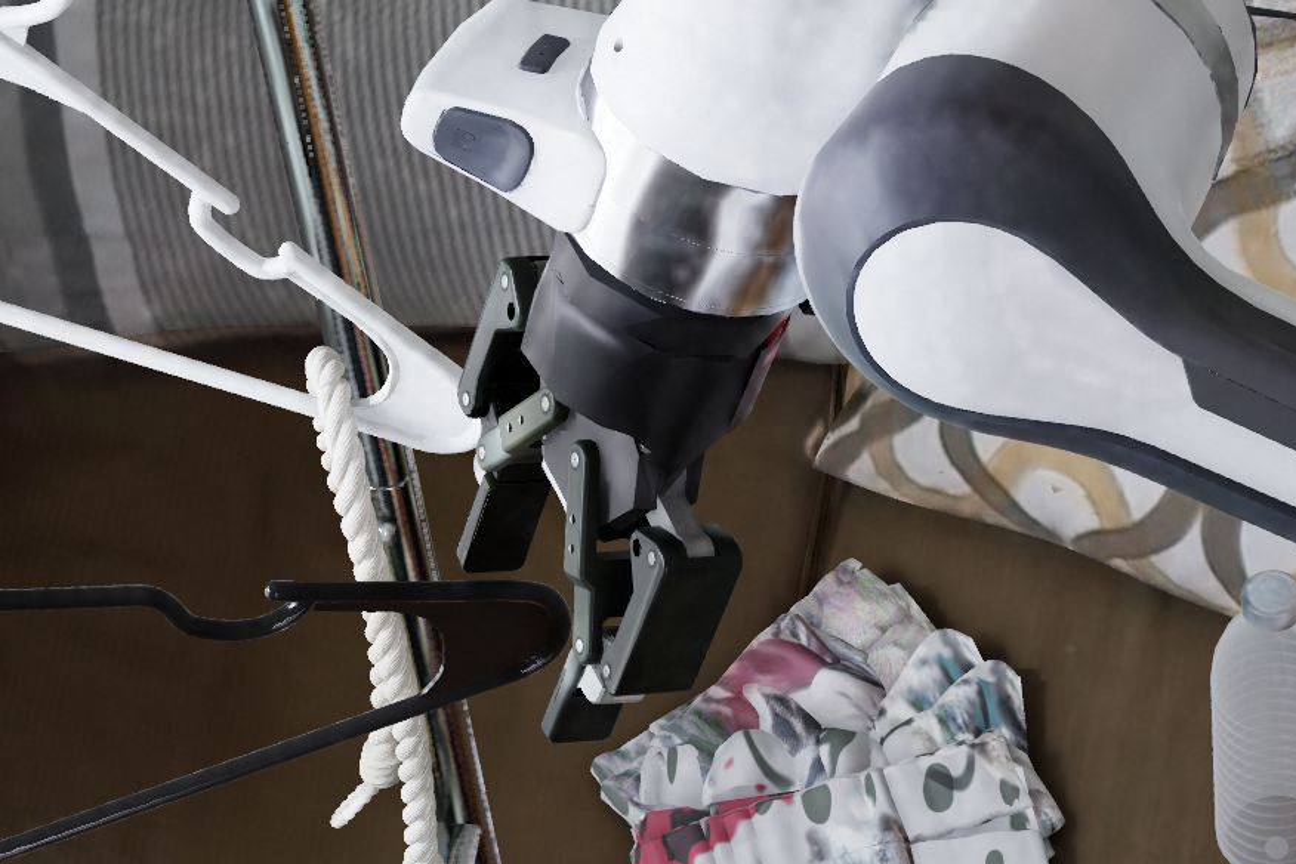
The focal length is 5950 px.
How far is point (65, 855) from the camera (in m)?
3.070
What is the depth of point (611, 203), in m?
1.706
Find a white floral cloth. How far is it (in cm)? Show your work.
Pixel: (755, 830)
Opposite edges: (631, 850), (1026, 733)
Size in the image = sqrt((1026 - 631)**2 + (850 - 733)**2) = 412 px
Physical size ~ 20.9 cm
Distance from the camera = focal length * physical size / size in the image = 5950 * 20.9 / 412 = 301.8 cm
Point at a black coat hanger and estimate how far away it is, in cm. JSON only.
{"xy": [478, 633], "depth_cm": 185.2}
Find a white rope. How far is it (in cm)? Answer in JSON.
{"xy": [388, 752], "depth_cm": 219.7}
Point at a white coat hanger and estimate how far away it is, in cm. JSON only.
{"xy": [429, 406], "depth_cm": 200.4}
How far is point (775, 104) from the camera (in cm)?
167.3
